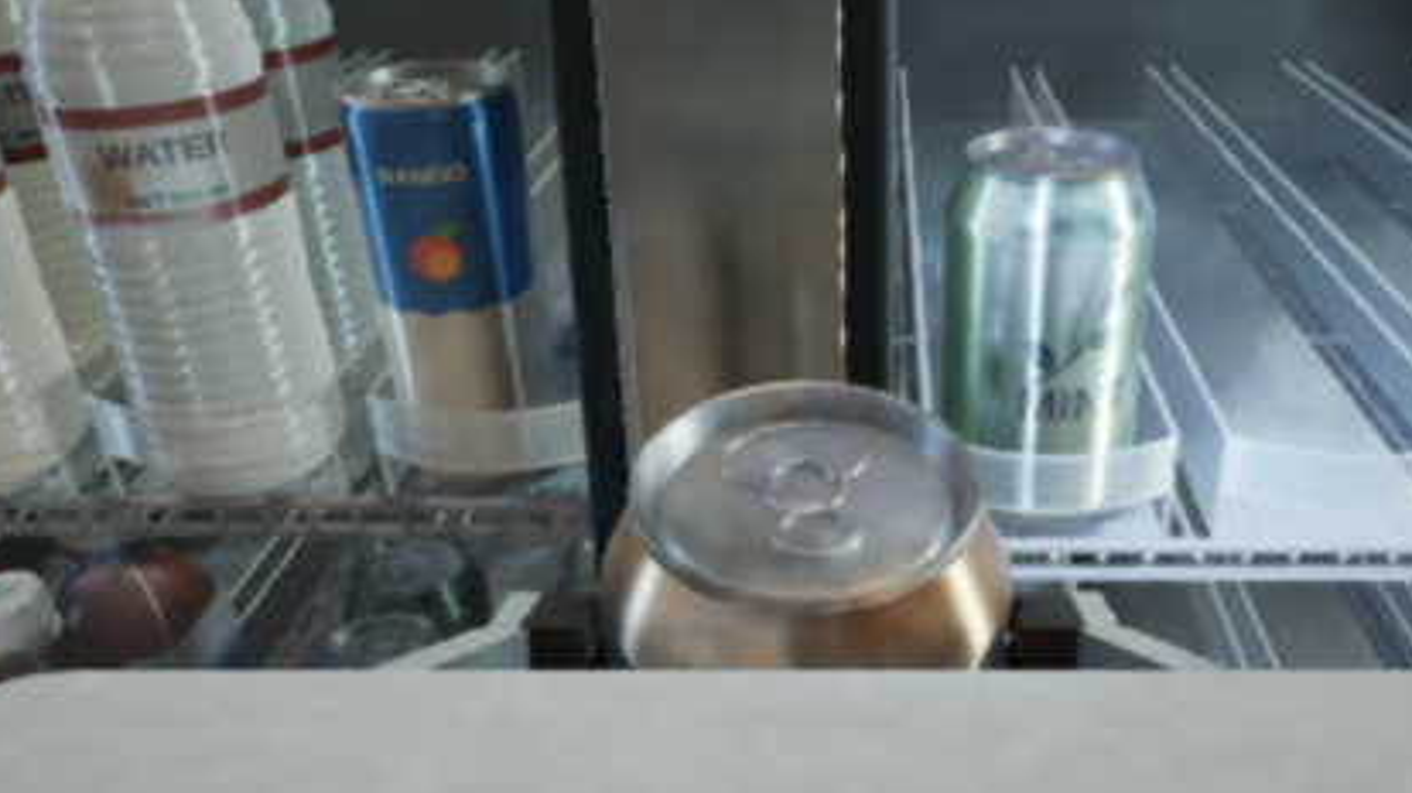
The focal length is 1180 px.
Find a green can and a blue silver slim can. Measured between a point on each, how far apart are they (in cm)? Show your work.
Green can: at (1017, 357), depth ≈ 36.4 cm
Blue silver slim can: at (442, 353), depth ≈ 37.1 cm
Offset in the image plane ≈ 18.0 cm
Depth offset = 37.1 - 36.4 = 0.7 cm
Straight-line distance = sqrt(offset in the image plane^2 + depth offset^2) = sqrt(18.0^2 + 0.7^2) = 18.0 cm
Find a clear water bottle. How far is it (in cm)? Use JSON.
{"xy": [206, 316], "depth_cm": 36.4}
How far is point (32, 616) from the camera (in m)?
0.404
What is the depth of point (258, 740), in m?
0.124
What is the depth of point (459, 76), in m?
0.378
